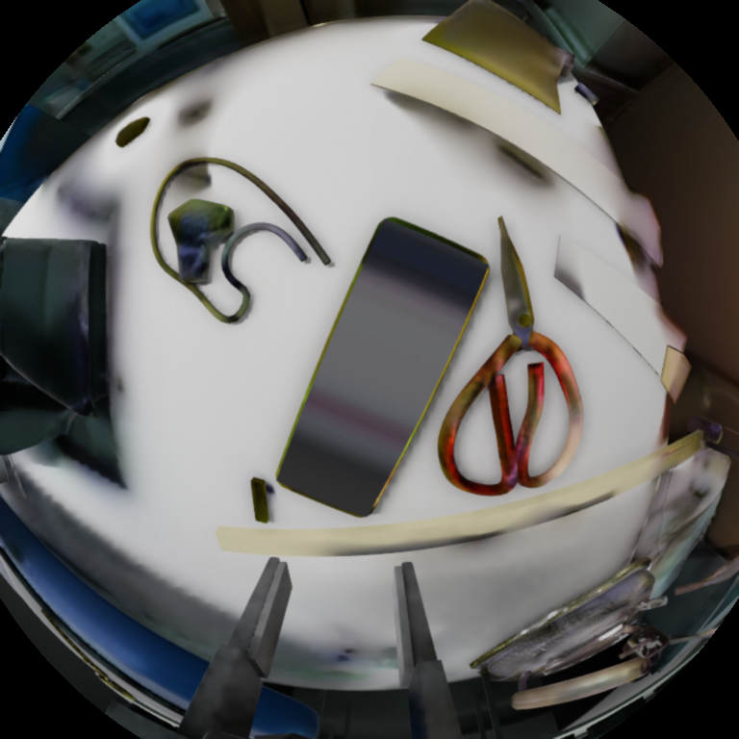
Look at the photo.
At what distance from the camera does the white paper strip at <624, 309> appear? Reply in plain English. Roughly 155 millimeters from the viewpoint.
distance from camera to the red handled scissors at <519, 326>? Reply in plain English. It's about 158 millimeters away.
Give me the direct distance from the red handled scissors at <519, 326> to the white paper strip at <624, 309>. Reply in plain English. roughly 96 millimeters
What's nearer the camera in this picture, the spot at <471, 133> or the spot at <697, 401>? Reply in plain English. Going with the spot at <471, 133>.
I need to know: is the spot at <113, 459> nearer the camera than the spot at <262, 155> is? Nope.
